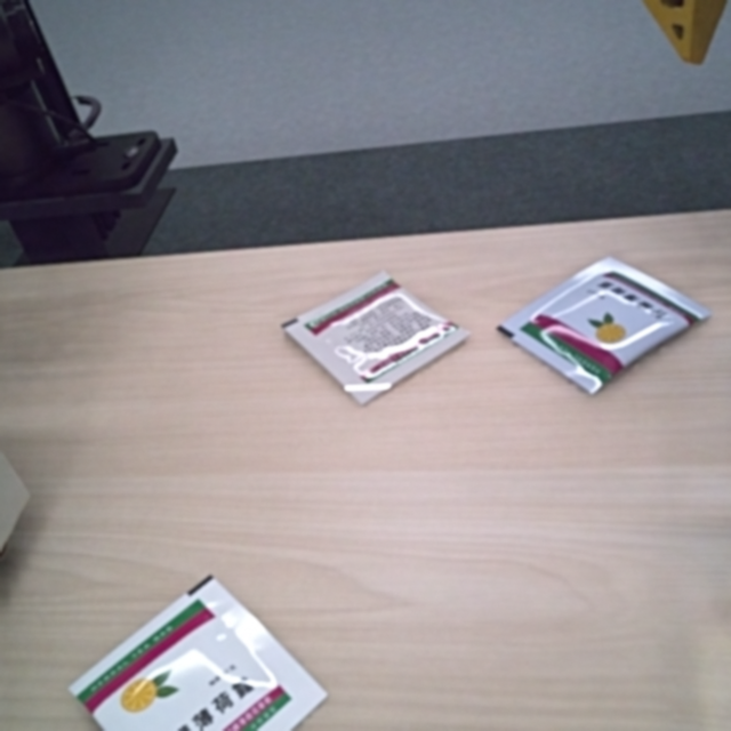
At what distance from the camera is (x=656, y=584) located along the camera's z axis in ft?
1.131

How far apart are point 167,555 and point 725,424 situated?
0.252 metres

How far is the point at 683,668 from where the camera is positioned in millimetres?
318

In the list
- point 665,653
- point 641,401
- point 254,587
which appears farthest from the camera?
point 641,401

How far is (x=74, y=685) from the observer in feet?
1.178

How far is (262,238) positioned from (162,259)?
4.199 ft

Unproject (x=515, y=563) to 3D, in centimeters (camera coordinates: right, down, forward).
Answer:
(6.0, 7.9, 36.3)

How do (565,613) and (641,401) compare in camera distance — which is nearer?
(565,613)

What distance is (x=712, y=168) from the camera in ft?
5.665

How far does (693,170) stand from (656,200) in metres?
0.120

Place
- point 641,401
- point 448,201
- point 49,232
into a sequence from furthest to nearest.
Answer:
point 448,201
point 49,232
point 641,401

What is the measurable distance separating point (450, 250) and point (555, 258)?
0.062 m

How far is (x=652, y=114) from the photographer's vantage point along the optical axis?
192.6 cm

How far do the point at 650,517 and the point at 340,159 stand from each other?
1.756 metres

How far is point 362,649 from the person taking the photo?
348 mm

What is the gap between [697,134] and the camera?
182.7 cm

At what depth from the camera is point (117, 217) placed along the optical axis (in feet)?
6.610

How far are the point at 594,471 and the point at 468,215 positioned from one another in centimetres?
142.1

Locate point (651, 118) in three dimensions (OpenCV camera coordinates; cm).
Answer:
(60.5, -52.3, 191.6)

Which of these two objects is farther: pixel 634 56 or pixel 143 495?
pixel 634 56

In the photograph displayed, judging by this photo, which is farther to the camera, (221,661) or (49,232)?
(49,232)

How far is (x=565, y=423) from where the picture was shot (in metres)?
0.415

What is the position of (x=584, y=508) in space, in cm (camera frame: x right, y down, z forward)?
(9.1, 6.0, 37.7)
